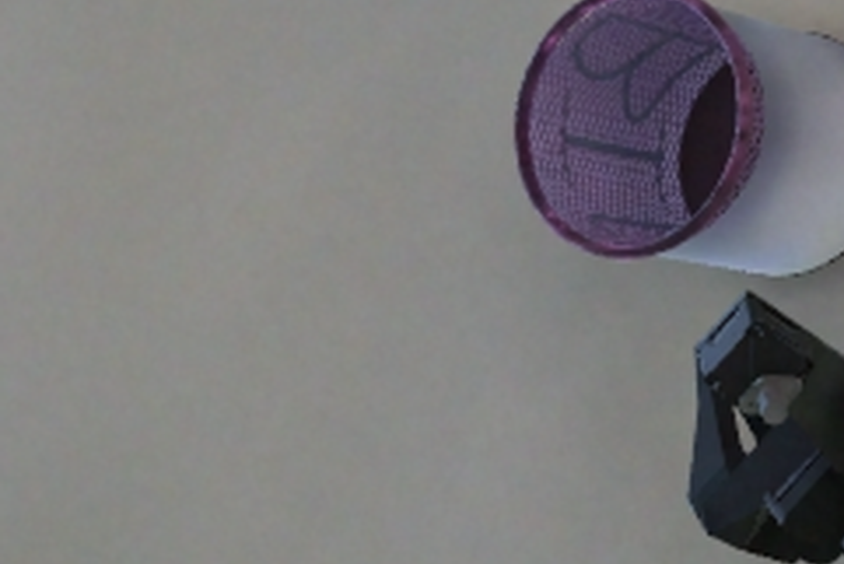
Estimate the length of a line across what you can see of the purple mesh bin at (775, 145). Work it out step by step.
Actual span ≈ 8.5 cm
Edge pixels: (666, 255), (745, 15)
Apparent span = √((745 - 666)² + (255 - 15)²) = 253 px
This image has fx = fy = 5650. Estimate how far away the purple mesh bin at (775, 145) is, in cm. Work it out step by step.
Distance = focal length · actual span / apparent span = 5650 · 8.5 / 253 = 189.8 cm
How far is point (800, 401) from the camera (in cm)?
172.5
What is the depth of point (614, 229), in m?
1.855
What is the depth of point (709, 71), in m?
1.915
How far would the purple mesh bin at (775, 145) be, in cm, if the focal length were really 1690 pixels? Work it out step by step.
Distance = focal length · actual span / apparent span = 1690 · 8.5 / 253 = 56.8 cm
